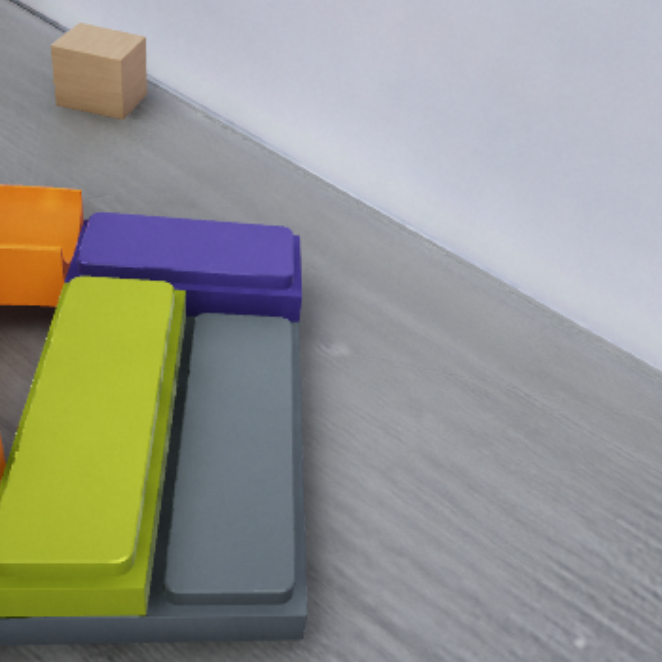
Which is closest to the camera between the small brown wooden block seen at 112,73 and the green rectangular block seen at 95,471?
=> green rectangular block
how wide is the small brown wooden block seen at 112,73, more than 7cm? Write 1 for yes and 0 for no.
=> 0
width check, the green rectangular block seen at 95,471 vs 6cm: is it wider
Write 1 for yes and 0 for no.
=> 0
